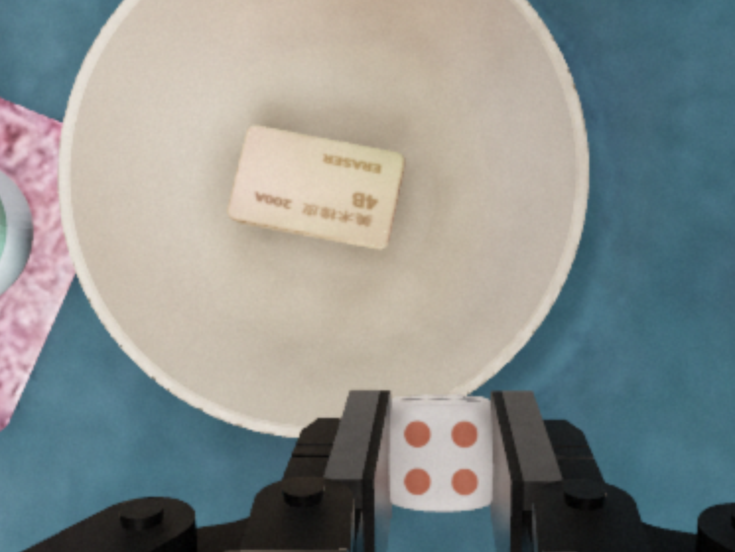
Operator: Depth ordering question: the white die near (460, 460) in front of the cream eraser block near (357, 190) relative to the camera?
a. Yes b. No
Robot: a. Yes
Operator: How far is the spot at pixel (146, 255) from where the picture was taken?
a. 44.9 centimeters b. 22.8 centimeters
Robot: b. 22.8 centimeters
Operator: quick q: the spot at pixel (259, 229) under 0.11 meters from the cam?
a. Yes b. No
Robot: b. No
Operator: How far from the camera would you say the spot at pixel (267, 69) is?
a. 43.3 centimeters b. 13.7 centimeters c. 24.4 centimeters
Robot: c. 24.4 centimeters
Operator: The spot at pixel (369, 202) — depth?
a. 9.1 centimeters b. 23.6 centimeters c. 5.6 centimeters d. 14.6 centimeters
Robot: b. 23.6 centimeters
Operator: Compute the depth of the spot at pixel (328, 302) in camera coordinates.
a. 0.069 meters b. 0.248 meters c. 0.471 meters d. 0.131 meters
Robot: b. 0.248 meters
